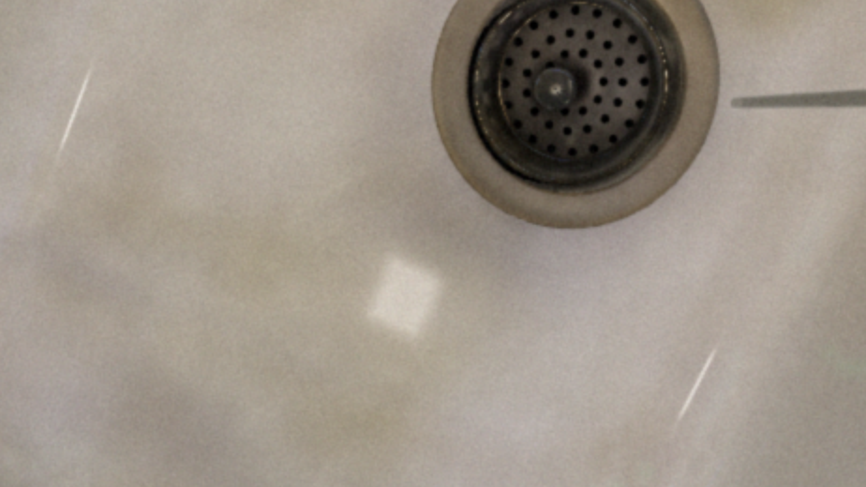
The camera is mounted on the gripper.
Operator: Determine the physical width of the sink drain strainer.
1) 8.2 centimetres
2) 13.0 centimetres
Robot: 1
